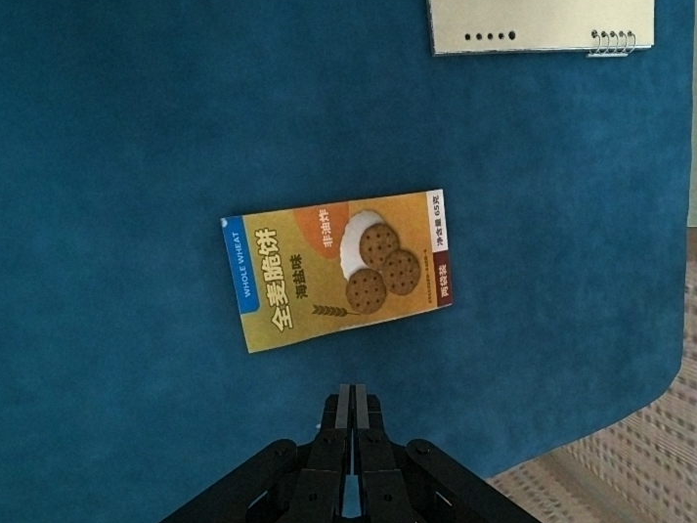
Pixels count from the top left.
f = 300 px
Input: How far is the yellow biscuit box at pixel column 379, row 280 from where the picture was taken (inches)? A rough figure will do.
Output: 8
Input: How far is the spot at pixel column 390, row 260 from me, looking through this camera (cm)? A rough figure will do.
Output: 21
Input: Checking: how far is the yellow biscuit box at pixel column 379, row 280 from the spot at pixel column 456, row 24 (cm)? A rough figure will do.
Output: 19
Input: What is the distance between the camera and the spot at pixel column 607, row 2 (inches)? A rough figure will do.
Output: 9
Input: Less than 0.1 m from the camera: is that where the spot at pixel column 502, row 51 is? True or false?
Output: false
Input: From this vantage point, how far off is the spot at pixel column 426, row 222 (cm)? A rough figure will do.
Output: 21
